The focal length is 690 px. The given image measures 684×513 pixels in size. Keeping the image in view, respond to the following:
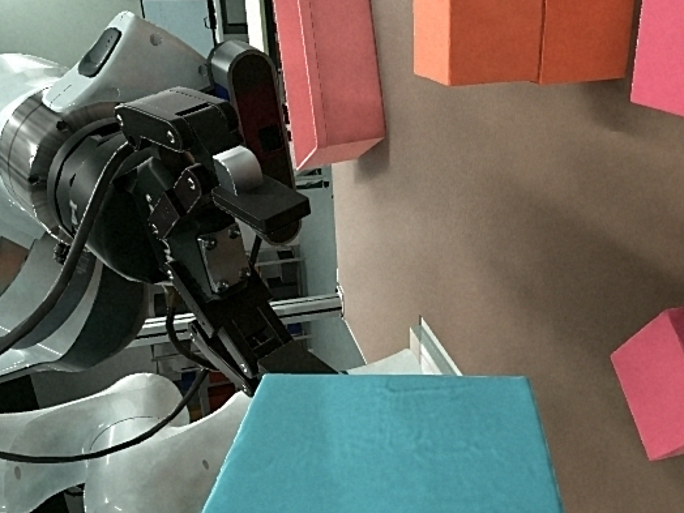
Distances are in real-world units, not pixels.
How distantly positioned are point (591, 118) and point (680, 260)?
12.6 cm

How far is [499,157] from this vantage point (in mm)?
611

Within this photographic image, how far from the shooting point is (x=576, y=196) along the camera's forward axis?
0.485 m

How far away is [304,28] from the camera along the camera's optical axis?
94.1 centimetres

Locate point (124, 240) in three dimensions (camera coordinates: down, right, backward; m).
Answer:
(-0.007, -0.104, -0.351)

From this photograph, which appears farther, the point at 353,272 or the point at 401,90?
the point at 353,272

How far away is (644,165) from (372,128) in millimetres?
591

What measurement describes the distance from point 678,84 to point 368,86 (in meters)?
0.710

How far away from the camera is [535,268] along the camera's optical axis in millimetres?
563

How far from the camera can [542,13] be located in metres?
0.388

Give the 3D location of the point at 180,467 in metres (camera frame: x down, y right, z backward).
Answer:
(0.223, -0.166, -0.737)

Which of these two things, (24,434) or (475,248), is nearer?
(475,248)

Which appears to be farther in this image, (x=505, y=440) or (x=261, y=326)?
(x=261, y=326)

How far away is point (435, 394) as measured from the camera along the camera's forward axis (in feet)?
0.465

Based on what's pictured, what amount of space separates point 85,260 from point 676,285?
0.377 meters

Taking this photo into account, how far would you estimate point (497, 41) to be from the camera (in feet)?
1.265

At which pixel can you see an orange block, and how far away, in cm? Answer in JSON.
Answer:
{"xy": [482, 18], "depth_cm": 37.9}

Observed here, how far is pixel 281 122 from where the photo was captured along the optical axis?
15.99 inches
